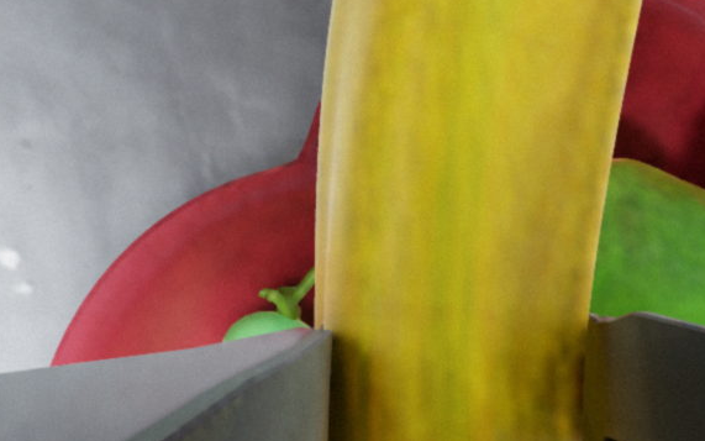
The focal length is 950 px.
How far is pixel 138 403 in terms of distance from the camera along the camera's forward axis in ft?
0.11

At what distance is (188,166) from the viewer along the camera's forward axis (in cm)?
21.3

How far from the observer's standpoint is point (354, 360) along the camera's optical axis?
0.07m

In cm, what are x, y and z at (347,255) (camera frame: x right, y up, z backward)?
(0.0, -0.3, -7.7)

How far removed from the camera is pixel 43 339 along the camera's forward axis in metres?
0.20

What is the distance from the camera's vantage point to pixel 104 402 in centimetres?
3.4

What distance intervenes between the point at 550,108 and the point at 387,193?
0.01 meters

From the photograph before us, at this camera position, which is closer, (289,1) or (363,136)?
(363,136)

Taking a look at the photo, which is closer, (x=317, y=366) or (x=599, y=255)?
(x=317, y=366)

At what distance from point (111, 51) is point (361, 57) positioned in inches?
5.72

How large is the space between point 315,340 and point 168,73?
0.533ft

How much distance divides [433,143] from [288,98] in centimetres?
14.7

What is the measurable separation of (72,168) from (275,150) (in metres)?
0.04

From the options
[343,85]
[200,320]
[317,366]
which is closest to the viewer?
[317,366]

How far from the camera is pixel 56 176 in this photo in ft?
0.68

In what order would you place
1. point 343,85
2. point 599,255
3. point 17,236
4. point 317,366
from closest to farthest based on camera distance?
1. point 317,366
2. point 343,85
3. point 599,255
4. point 17,236

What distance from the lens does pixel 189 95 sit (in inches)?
8.48

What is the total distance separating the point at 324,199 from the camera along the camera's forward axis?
0.09 metres

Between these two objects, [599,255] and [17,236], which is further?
[17,236]

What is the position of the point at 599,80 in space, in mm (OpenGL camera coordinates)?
(21, 12, -80)

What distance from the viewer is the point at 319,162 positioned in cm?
9.2

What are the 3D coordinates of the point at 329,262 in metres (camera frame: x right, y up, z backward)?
(-0.002, -0.004, -0.082)

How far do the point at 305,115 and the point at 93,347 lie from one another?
0.09m
